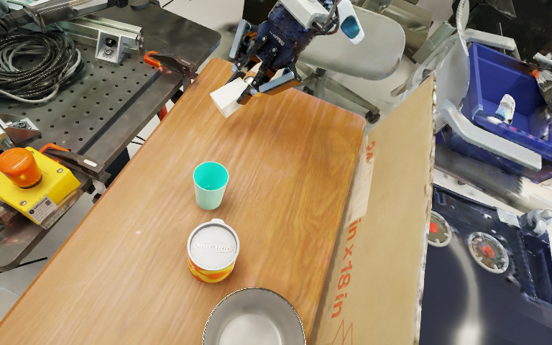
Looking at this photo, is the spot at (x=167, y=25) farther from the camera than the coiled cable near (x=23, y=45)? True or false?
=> true
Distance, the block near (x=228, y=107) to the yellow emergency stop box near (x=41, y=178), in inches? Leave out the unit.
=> 10.8
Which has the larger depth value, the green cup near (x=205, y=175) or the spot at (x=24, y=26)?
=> spot at (x=24, y=26)
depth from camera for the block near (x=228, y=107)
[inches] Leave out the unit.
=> 21.6
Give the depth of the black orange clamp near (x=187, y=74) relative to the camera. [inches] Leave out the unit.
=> 25.4
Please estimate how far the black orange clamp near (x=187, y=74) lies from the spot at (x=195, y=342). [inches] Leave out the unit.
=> 18.0
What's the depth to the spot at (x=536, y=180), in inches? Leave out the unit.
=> 42.7
